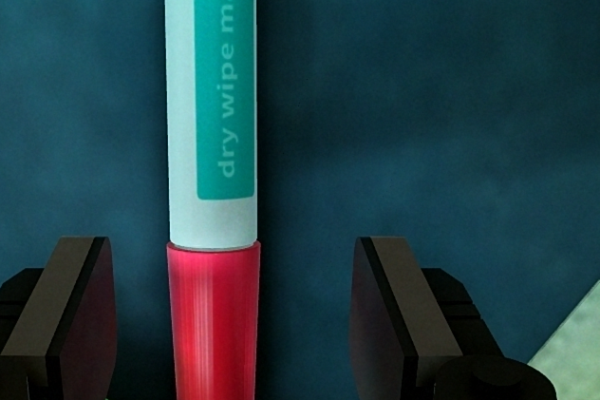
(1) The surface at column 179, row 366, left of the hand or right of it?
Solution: left
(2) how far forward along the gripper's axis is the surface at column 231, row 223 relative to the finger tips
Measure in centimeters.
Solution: 3.6
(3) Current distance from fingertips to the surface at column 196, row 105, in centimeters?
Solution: 4.6
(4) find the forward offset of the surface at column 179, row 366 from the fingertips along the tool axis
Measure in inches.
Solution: 1.3
